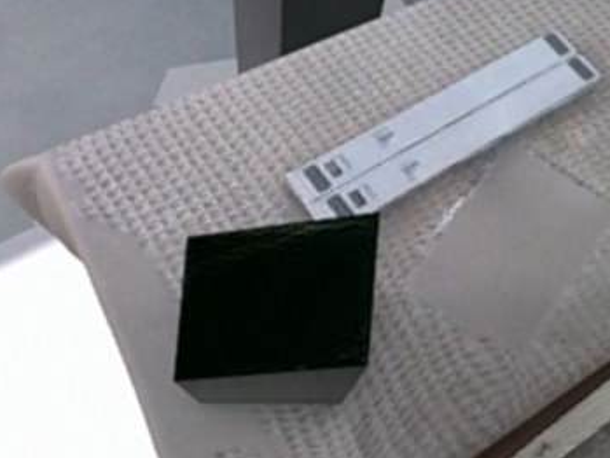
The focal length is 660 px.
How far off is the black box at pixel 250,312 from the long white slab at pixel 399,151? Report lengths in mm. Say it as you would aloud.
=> two hundred eight millimetres
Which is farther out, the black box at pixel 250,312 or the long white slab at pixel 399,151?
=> the long white slab
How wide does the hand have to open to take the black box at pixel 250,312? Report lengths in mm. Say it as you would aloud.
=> one hundred nine millimetres
